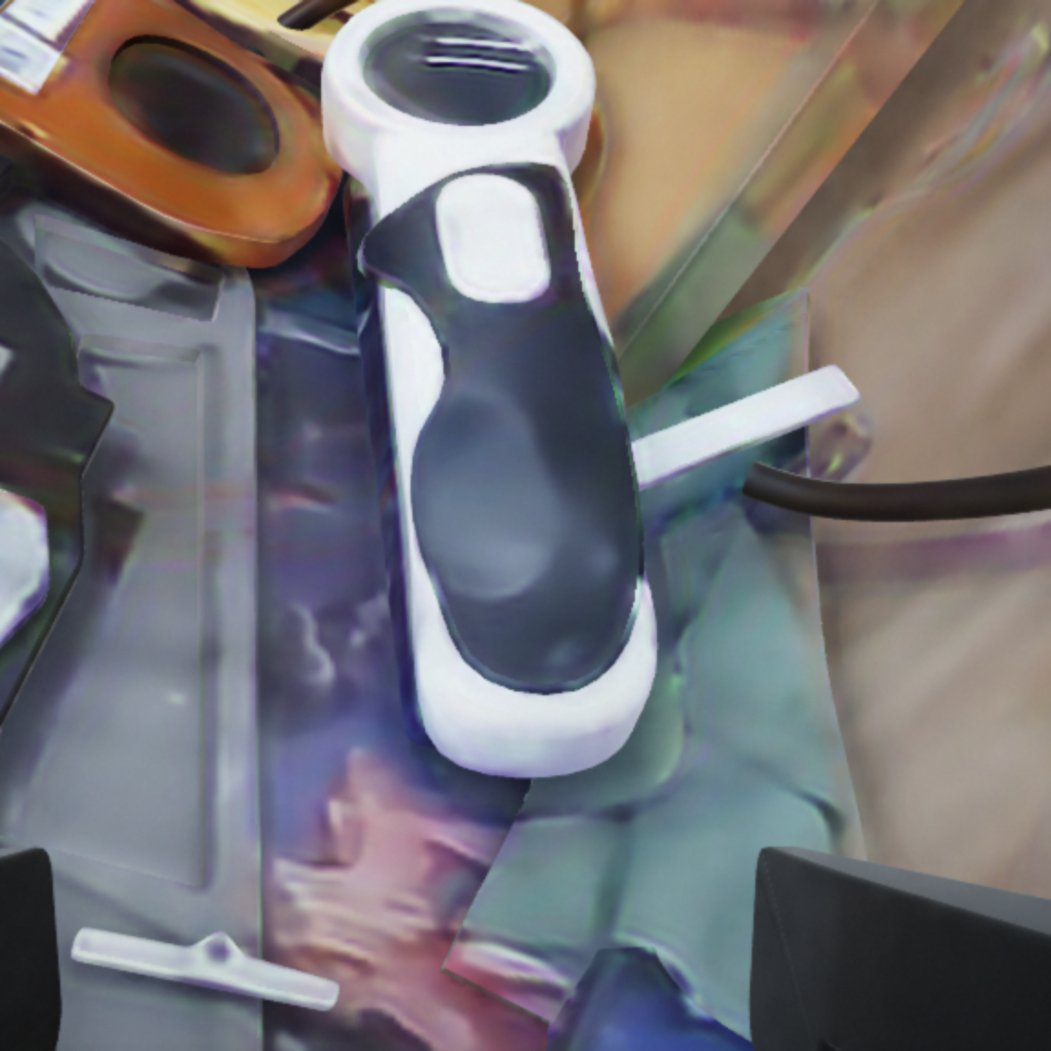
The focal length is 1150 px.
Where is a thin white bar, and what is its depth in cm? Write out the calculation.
Location: (221, 955)
Edges: (78, 932), (339, 984)
Size in pixels = √((339 − 78)² + (984 − 932)²) = 266 px
Actual size ≈ 2.7 cm
Distance = focal length × actual size / size in pixels = 1150 × 2.7 / 266 = 11.7 cm
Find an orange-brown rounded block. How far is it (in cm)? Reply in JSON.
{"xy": [150, 124], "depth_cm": 18.6}
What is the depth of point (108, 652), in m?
0.137
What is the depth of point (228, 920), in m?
0.122
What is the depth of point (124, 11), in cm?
19.6
